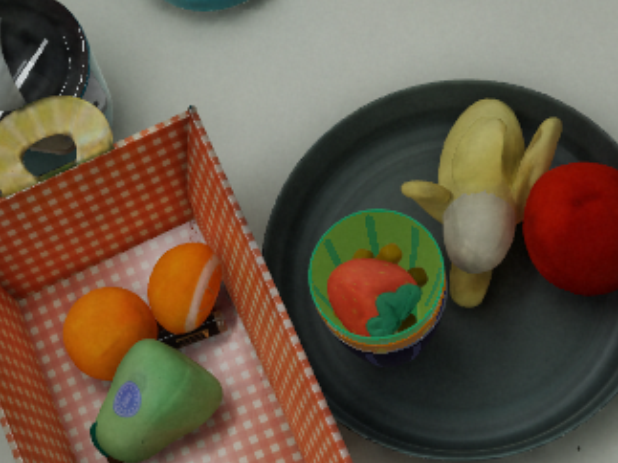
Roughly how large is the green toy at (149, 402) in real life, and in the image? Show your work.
True span ≈ 8.2 cm
Edge pixels: (99, 453), (193, 359)
Span in pixels = √((193 − 99)² + (453 − 359)²) = 133 px
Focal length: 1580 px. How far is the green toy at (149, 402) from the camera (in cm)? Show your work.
Distance = focal length × true span / span in pixels = 1580 × 8.2 / 133 = 97.4 cm
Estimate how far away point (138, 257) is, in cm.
103.5
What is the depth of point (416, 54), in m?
1.055
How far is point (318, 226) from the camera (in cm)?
102.7
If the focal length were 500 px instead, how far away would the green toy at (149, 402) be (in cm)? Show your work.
Distance = focal length × true span / span in pixels = 500 × 8.2 / 133 = 30.8 cm
